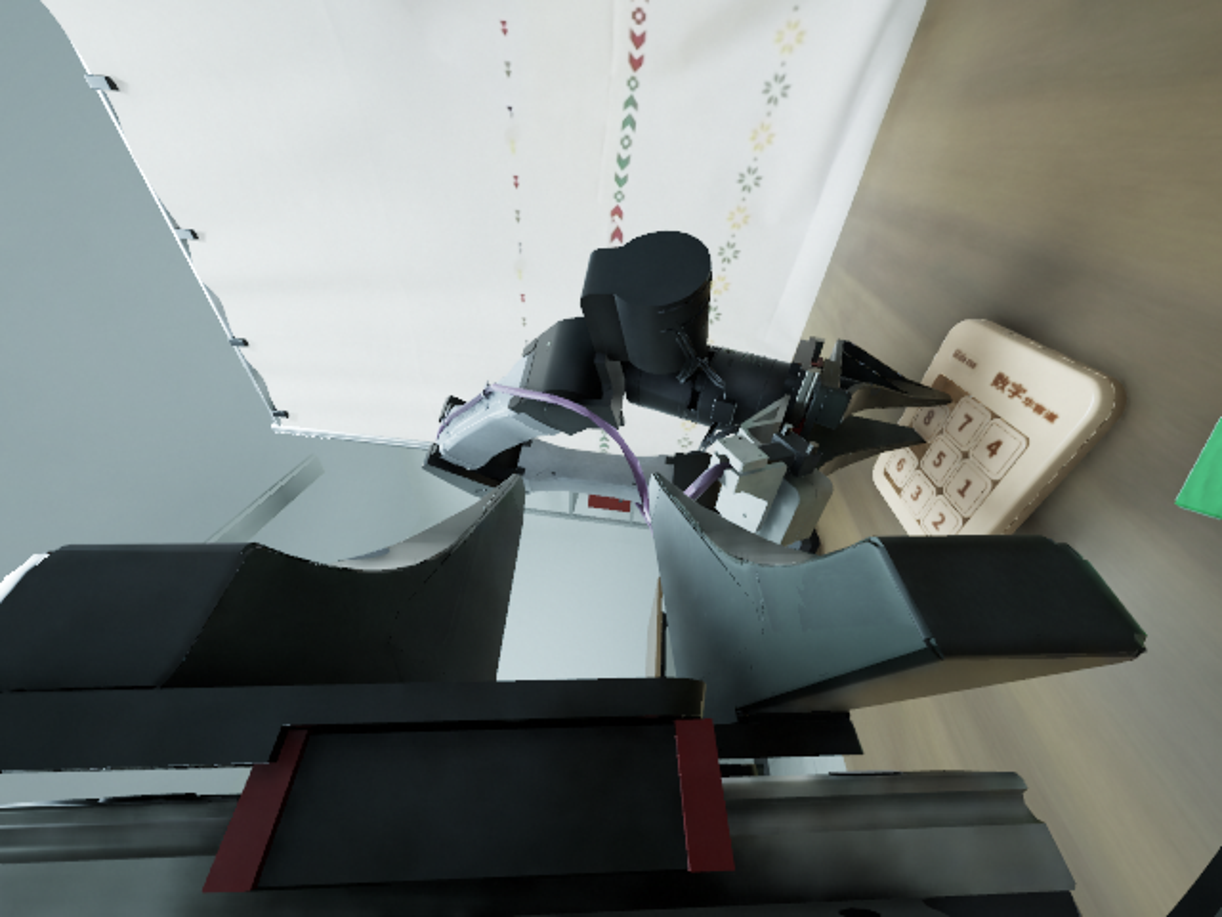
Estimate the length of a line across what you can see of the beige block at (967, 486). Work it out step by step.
True size ≈ 2.7 cm
Opposite edges: (952, 505), (981, 470)
Apparent size = sqrt((981 - 952)^2 + (505 - 470)^2) = 45 px
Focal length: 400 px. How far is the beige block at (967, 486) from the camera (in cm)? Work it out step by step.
Depth = focal length * true size / apparent size = 400 * 2.7 / 45 = 24.0 cm
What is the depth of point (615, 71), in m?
0.445
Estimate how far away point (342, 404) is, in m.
0.767
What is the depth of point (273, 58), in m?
0.461
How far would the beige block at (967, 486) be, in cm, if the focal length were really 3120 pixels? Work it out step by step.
Depth = focal length * true size / apparent size = 3120 * 2.7 / 45 = 187.2 cm
